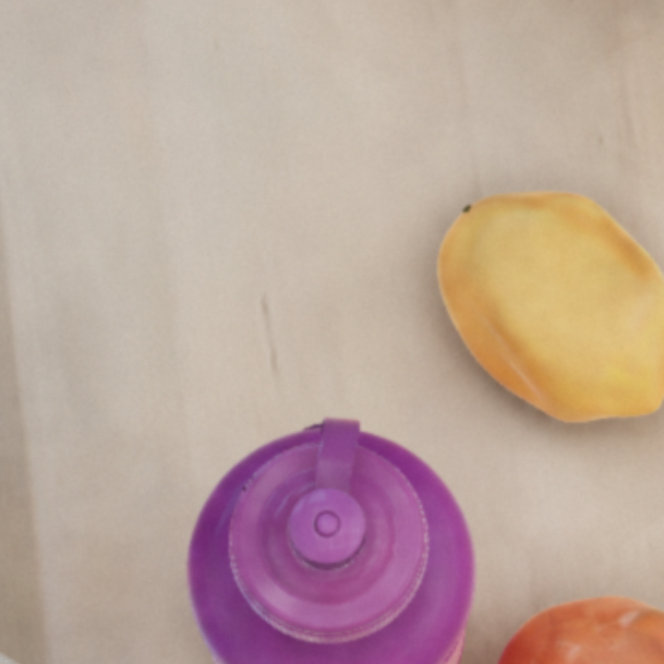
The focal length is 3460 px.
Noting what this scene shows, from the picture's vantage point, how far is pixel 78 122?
1025mm

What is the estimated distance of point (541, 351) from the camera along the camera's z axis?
3.152 ft

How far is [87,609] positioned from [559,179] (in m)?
0.187

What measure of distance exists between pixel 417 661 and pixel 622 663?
0.291 feet

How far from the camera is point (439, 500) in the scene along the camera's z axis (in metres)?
0.865

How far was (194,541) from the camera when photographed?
0.868m

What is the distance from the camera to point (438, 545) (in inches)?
33.86

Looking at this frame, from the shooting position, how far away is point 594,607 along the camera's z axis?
0.945m

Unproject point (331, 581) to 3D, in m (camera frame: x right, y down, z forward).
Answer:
(0.000, 0.059, 0.810)

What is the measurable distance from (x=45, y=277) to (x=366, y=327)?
0.095 meters

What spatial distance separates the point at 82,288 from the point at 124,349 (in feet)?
0.072

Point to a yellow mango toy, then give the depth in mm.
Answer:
(515, 308), 960 mm

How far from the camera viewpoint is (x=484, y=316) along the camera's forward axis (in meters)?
0.968

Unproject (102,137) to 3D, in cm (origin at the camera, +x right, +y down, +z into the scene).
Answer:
(-6.7, -5.7, 102.4)

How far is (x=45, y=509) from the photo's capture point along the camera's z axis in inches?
39.42
